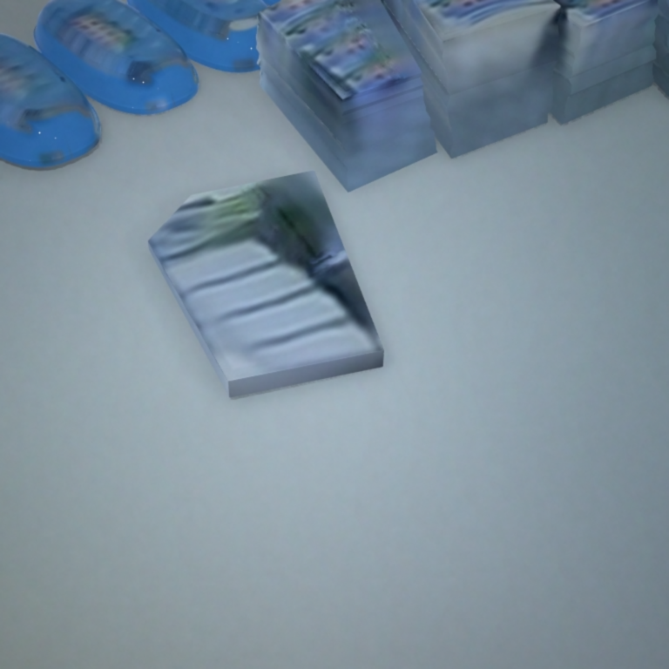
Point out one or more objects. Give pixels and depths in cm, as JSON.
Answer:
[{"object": "flat block", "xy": [287, 260], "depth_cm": 47.9}]

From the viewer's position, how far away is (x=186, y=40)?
1.983 ft

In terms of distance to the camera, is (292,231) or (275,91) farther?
(275,91)

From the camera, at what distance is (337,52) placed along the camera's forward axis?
53.7cm

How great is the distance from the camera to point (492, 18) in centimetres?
52.6

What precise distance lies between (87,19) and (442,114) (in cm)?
19.6

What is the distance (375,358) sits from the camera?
0.443m

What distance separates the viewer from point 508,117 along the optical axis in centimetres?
55.3

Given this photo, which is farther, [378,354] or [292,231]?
[292,231]

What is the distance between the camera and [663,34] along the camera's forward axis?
22.37 inches

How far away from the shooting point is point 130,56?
1.871ft

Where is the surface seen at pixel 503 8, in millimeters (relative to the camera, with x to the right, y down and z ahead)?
(79, -152, 533)

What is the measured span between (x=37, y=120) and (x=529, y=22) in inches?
9.15

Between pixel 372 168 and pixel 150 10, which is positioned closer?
pixel 372 168

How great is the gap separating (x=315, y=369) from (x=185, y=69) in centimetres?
21.3

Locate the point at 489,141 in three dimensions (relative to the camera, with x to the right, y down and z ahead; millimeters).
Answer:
(75, -94, 555)

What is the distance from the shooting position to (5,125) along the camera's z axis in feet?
1.750

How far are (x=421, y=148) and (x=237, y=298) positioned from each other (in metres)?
0.136
